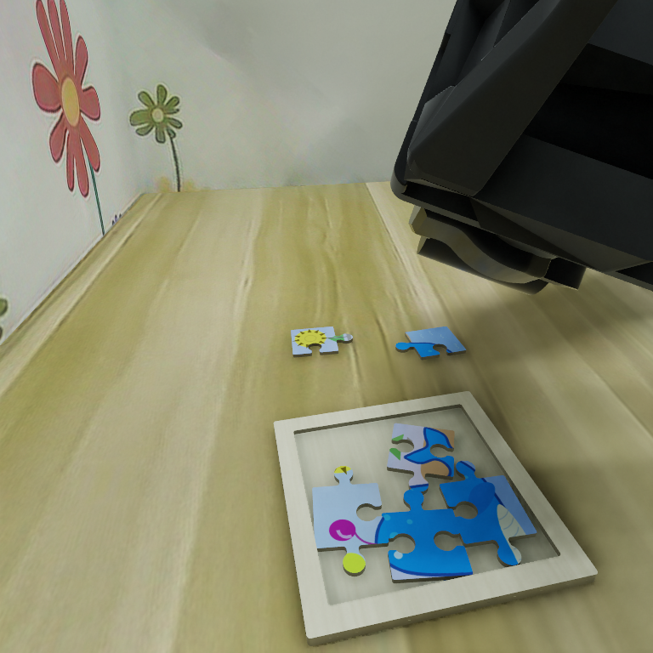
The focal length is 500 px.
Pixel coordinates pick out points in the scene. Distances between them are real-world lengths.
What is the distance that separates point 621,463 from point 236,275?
1.019 feet

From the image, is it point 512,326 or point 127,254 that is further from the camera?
point 127,254

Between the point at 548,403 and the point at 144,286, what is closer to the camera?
the point at 548,403

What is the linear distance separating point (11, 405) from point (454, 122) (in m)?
0.289

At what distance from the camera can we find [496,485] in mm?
218

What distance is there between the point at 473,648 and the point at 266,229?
430 millimetres

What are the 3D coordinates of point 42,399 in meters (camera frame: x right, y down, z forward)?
(-0.166, 0.042, 0.291)

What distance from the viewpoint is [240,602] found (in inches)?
7.22

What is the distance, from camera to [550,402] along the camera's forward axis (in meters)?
0.273

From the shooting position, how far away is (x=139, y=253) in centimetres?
47.8

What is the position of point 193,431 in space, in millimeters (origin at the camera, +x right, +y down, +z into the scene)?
(-70, 55, 263)

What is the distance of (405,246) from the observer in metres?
0.471

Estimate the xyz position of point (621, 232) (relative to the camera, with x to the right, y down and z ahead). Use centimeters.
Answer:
(7.5, -2.4, 12.7)

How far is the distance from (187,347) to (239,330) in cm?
3.8

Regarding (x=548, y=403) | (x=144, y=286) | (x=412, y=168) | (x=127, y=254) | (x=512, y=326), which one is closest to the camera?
(x=412, y=168)

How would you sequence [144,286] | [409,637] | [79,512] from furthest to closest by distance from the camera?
[144,286]
[79,512]
[409,637]

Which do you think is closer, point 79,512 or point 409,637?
point 409,637

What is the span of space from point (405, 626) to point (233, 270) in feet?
1.061

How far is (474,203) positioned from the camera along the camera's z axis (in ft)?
0.474

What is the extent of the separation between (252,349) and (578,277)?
0.200 meters

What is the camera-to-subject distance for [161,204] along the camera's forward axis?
613 millimetres

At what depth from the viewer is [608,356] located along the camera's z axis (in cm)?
30.7

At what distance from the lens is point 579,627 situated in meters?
0.172
